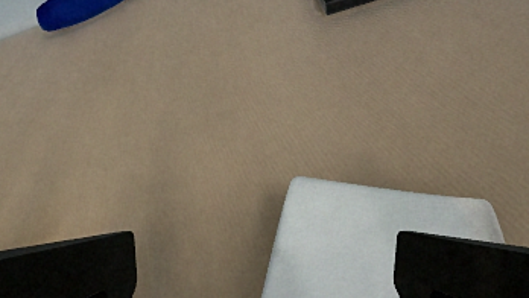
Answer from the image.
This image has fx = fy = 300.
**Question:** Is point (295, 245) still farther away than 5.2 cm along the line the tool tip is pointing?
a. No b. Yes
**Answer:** b

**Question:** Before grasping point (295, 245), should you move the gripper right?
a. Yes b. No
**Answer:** a

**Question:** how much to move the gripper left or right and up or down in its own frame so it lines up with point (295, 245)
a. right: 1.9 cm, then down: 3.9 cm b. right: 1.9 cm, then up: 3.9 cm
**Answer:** a

